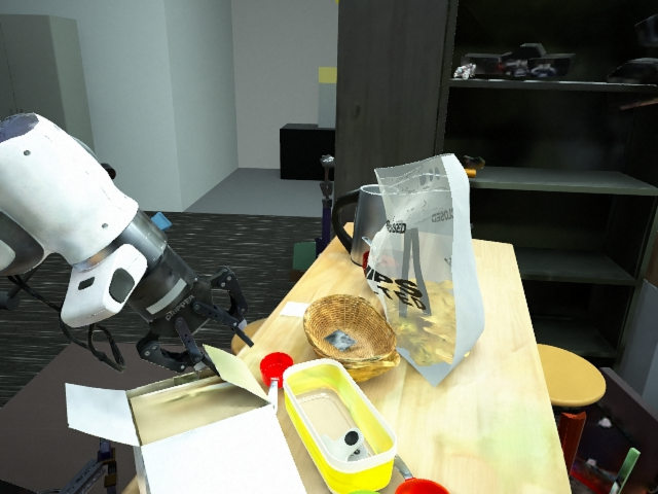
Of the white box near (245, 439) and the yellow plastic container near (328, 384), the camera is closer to the white box.
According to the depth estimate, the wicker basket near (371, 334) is 98.2 centimetres from the camera.
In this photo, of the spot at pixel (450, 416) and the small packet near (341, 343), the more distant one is the small packet near (341, 343).
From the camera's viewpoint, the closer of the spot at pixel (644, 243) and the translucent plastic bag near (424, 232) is the translucent plastic bag near (424, 232).
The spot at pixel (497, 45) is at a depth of 205.3 centimetres.
